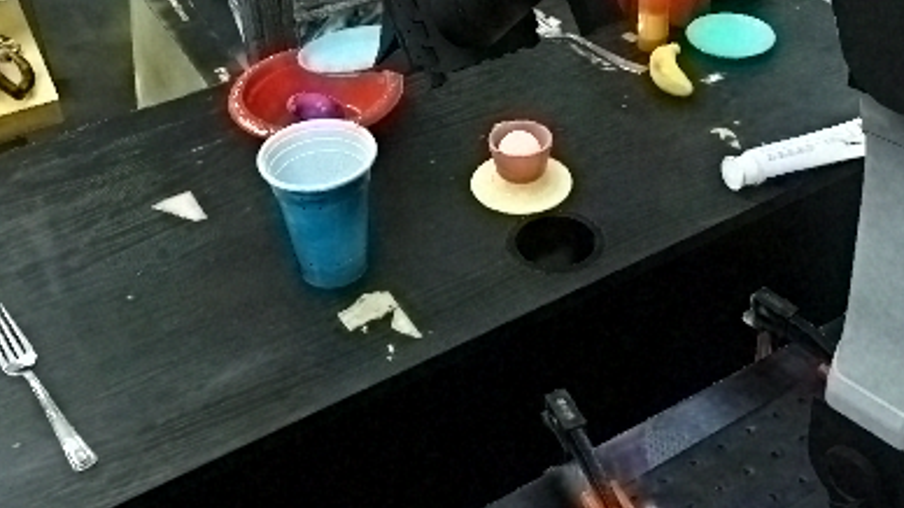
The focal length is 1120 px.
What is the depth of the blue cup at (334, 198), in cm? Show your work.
True span ≈ 14.1 cm
Endpoints: (303, 121), (364, 272)
Span in pixels = √((364 − 303)² + (272 − 121)²) = 163 px
Depth = focal length × true span ÷ span in pixels = 1120 × 14.1 ÷ 163 = 96.9 cm
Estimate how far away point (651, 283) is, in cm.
100.9
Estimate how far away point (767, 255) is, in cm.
109.0
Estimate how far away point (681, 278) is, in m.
1.031
